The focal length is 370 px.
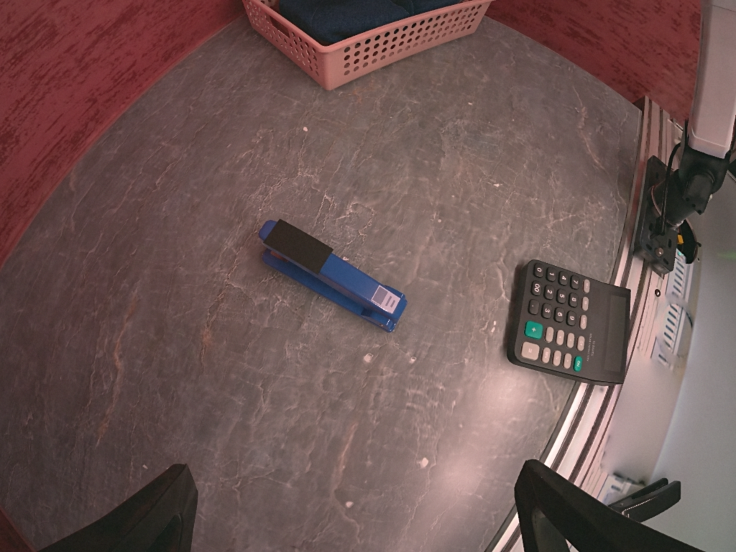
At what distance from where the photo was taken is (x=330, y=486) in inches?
12.00

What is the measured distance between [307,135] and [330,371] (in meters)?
0.28

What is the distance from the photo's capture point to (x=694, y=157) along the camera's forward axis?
299 mm

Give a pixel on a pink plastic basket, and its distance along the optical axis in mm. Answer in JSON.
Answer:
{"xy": [324, 71], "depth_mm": 417}

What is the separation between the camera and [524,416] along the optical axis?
1.100 ft

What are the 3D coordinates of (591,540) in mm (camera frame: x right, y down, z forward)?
(46, 54, 52)

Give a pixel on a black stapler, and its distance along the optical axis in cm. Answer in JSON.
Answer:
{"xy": [651, 496], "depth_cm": 27.4}

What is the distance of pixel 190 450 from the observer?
305 millimetres

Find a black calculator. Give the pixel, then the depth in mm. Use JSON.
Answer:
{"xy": [569, 307], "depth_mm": 354}

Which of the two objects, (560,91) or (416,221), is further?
(560,91)

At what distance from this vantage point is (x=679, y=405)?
33.9 centimetres

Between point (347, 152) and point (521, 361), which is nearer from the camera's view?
point (521, 361)

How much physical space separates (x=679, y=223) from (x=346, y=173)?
47.3 centimetres

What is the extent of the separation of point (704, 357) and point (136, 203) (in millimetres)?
793

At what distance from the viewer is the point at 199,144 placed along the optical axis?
0.42 metres

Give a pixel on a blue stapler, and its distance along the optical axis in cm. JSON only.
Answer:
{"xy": [325, 277], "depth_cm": 32.4}

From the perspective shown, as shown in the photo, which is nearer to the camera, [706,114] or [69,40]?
[706,114]

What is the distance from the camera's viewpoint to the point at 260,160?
413mm

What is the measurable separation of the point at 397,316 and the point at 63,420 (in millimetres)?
395

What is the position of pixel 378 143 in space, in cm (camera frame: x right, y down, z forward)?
(1.3, -16.2, 43.1)

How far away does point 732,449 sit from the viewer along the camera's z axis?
12.46 inches
